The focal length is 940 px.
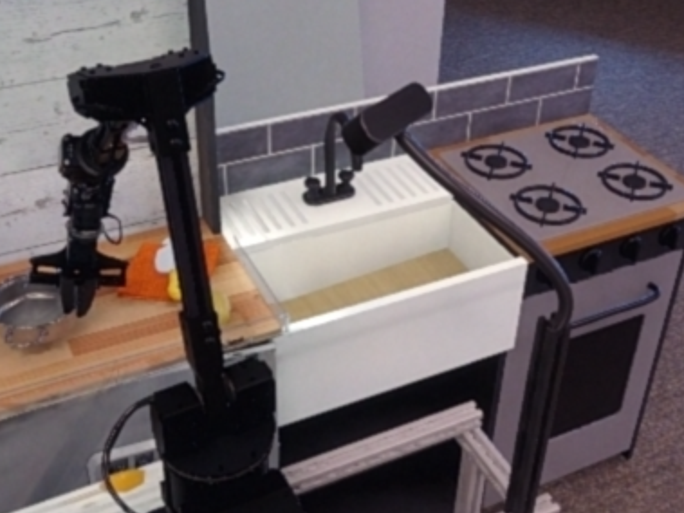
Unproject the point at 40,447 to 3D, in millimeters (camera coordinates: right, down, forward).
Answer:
(-313, 196, 993)

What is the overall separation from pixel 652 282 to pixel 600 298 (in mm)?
92

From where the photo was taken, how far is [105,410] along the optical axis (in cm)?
99.4

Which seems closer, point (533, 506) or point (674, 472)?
point (533, 506)

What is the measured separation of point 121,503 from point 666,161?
1973mm

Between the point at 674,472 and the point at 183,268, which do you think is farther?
the point at 674,472

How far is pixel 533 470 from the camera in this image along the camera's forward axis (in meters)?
0.814

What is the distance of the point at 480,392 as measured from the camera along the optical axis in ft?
4.417

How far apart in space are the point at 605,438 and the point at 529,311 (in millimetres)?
386

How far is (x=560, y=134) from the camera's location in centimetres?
138.6

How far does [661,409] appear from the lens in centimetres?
168.6

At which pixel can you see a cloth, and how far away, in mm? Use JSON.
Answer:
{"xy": [154, 284], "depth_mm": 1085}

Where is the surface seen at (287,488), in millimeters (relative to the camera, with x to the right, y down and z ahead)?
(-43, 187, 775)

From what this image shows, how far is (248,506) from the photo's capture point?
0.760m

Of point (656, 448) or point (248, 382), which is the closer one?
point (248, 382)

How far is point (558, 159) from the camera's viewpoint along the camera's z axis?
1342 mm

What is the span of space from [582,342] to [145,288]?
2.082 feet

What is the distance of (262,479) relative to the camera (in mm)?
786
